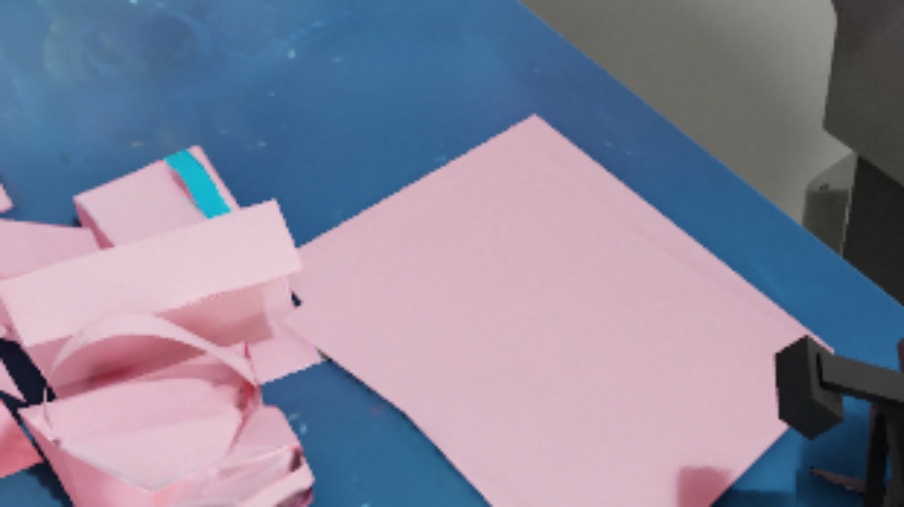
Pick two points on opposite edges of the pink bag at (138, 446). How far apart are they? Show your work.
Physical size ≈ 11.9 cm
Endpoints: (64, 485), (259, 384)
Apparent size = √((259 − 64)² + (485 − 384)²) = 220 px
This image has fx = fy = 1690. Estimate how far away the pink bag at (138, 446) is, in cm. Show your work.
Distance from the camera = focal length × physical size / apparent size = 1690 × 11.9 / 220 = 91.4 cm
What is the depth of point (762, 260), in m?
1.12
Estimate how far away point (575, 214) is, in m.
1.14
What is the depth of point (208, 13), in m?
1.28
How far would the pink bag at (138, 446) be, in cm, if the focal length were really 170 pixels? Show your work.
Distance from the camera = focal length × physical size / apparent size = 170 × 11.9 / 220 = 9.2 cm
